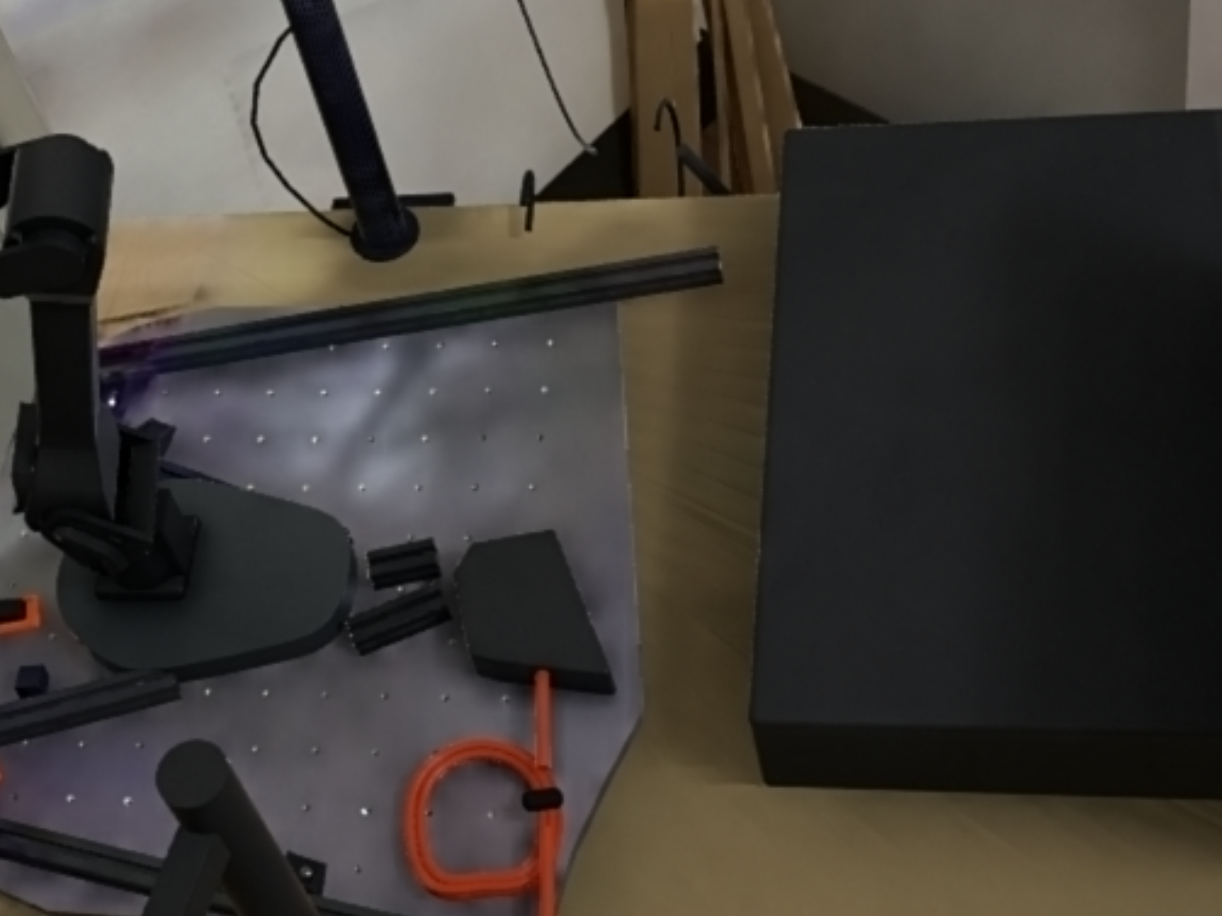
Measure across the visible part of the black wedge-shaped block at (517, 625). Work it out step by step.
Physical size ~ 7.9 cm
Opposite edges: (466, 643), (584, 604)
Size in the image = sqrt((584 - 466)**2 + (643 - 604)**2) = 124 px
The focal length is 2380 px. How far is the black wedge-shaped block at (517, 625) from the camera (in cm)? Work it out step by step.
Depth = focal length * physical size / size in the image = 2380 * 7.9 / 124 = 151.6 cm
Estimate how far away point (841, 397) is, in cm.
150.2
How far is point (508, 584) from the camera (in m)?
1.533
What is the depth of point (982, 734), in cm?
135.5
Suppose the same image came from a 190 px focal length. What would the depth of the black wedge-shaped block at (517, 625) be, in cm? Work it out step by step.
Depth = focal length * physical size / size in the image = 190 * 7.9 / 124 = 12.1 cm
